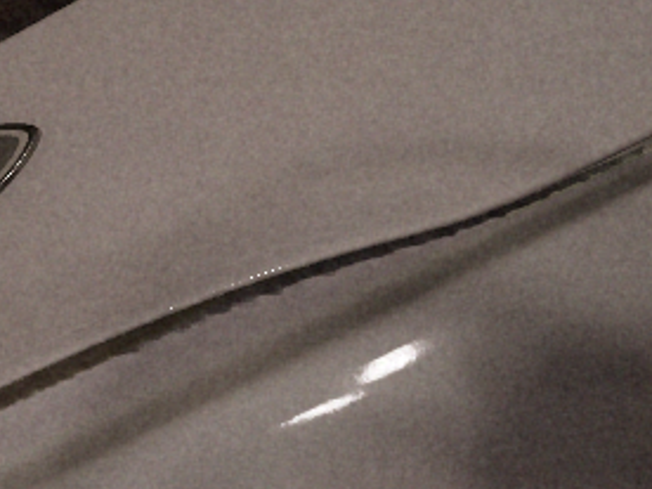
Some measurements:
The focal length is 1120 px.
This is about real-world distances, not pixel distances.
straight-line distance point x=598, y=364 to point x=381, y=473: 68 millimeters
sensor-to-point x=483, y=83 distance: 331 millimeters
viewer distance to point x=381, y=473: 314 millimeters
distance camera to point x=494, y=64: 332 millimeters
